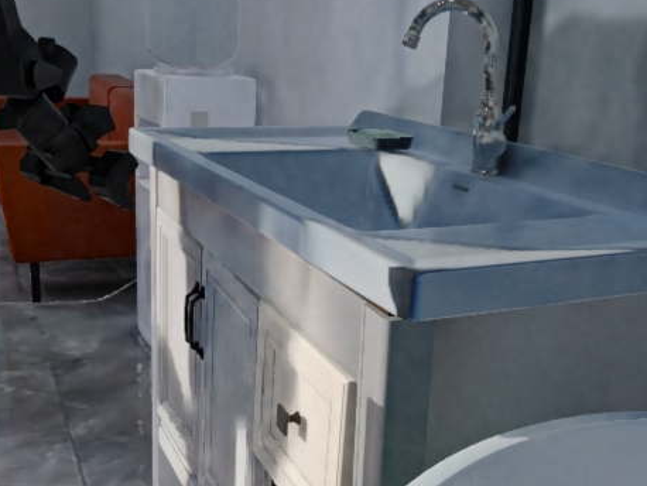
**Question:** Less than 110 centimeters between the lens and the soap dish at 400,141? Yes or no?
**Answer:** No

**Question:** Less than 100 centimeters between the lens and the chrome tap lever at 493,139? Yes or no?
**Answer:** No

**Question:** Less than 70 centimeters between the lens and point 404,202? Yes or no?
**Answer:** No

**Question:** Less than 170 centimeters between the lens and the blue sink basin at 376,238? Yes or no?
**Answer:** Yes

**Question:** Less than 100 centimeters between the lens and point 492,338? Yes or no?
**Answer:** Yes

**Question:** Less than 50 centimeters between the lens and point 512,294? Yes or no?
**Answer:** No

